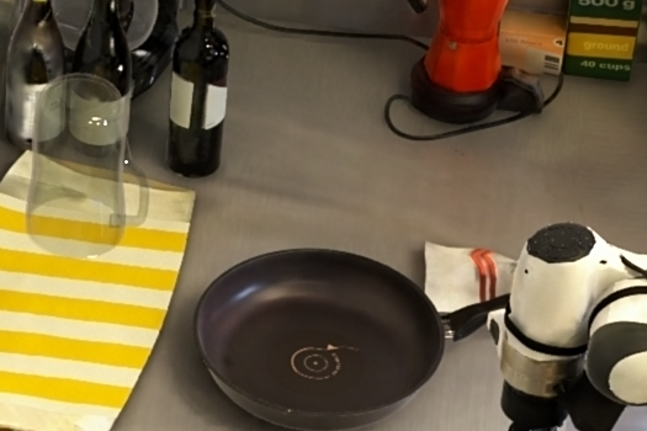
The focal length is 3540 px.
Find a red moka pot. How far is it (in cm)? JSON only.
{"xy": [475, 25], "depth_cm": 468.3}
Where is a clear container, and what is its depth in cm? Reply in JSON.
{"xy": [95, 163], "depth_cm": 443.5}
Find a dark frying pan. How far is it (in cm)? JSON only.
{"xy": [284, 307], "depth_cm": 448.5}
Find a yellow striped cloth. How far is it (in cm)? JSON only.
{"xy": [70, 341], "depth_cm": 442.0}
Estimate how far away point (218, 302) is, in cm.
444.2
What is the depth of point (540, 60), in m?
4.847
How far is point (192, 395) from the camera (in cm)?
436.4
